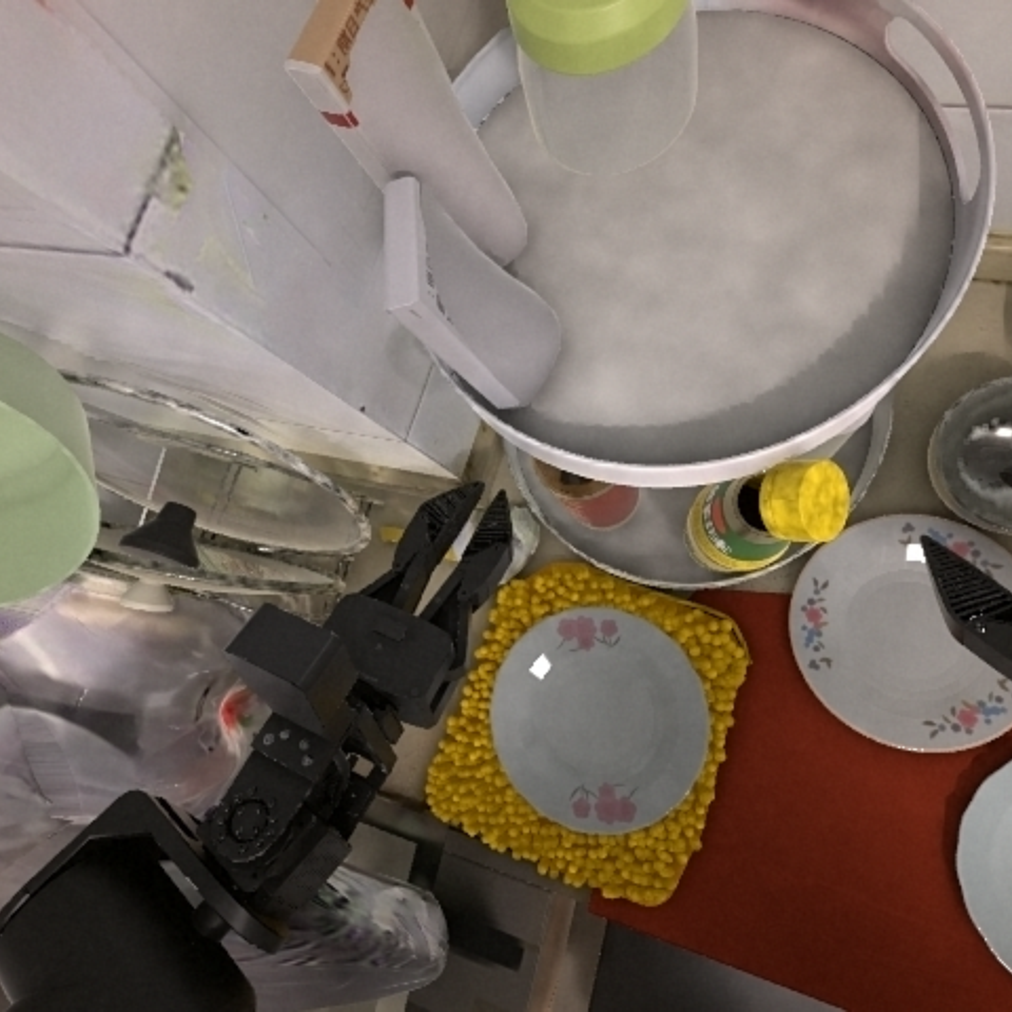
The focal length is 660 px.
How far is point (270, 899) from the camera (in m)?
0.324
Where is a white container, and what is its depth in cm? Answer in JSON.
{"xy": [517, 329], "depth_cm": 26.8}
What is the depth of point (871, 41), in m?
0.294
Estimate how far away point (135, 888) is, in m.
0.327
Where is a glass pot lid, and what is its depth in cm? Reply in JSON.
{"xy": [287, 568], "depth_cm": 60.6}
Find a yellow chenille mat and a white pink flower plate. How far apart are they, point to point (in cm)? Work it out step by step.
Yellow chenille mat: pixel (466, 772), depth ≈ 54.2 cm
White pink flower plate: pixel (591, 707), depth ≈ 53.6 cm
Offset in the image plane ≈ 11.5 cm
Depth offset = 54.2 - 53.6 = 0.6 cm
Straight-line distance = sqrt(offset in the image plane^2 + depth offset^2) = sqrt(11.5^2 + 0.6^2) = 11.5 cm
